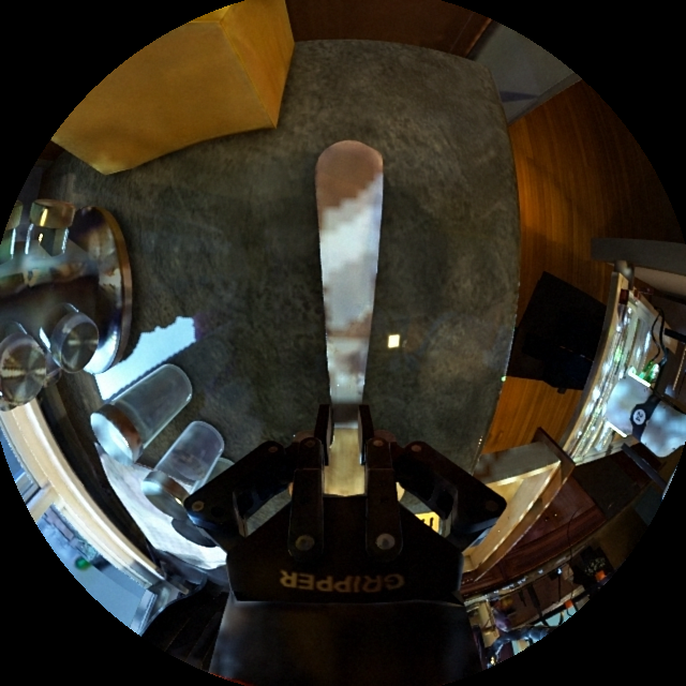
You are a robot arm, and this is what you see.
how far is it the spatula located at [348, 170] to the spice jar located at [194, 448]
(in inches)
Roughly 8.9 inches in a straight line.
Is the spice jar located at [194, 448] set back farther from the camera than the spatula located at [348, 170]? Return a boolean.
true
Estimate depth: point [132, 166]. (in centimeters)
Somewhere near 12.0 centimeters.
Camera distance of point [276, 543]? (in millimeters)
Maybe 62 millimeters.
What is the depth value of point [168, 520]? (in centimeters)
I'd say 22.6 centimeters.
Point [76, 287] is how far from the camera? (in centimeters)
It's roughly 11.1 centimeters from the lens.
